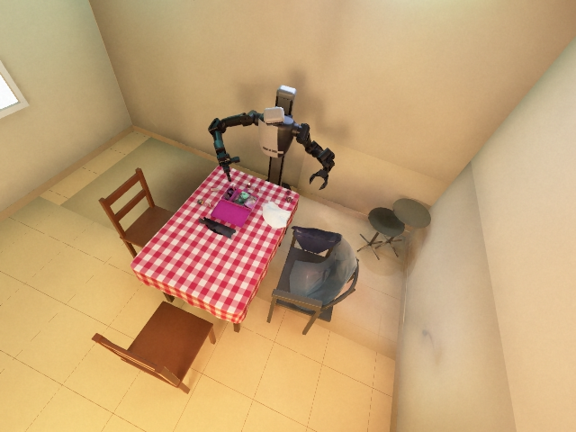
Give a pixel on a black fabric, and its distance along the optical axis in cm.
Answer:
[225, 230], 206.4 cm

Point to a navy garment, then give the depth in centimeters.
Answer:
[312,243], 231.4 centimeters

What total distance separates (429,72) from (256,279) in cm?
206.5

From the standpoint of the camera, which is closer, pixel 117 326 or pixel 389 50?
pixel 389 50

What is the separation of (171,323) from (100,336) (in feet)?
1.806

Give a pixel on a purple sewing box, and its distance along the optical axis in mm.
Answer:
(238, 212), 2191 mm

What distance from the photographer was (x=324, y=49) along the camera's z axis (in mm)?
2227

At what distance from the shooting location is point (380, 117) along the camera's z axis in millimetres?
2436

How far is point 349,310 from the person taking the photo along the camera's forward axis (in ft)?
8.572

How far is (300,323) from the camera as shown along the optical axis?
2.463 meters

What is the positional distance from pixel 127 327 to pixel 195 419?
3.072ft

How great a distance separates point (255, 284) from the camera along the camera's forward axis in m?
1.838

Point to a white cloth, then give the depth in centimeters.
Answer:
(276,213), 223.1 centimeters

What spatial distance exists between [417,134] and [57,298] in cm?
352.6

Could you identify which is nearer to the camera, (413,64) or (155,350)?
(155,350)

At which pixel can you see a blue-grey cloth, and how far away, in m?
[310, 274], 2.282 m

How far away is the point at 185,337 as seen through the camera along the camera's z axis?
185.3 cm

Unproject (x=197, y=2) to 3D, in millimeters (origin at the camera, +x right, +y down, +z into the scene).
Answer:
(-805, -1902, 2348)

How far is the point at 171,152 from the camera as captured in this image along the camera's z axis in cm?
370.7

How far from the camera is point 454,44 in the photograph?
74.33 inches

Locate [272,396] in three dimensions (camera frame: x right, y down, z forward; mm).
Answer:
(-124, 1421, 2078)

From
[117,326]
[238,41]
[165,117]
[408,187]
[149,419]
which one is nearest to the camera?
[149,419]
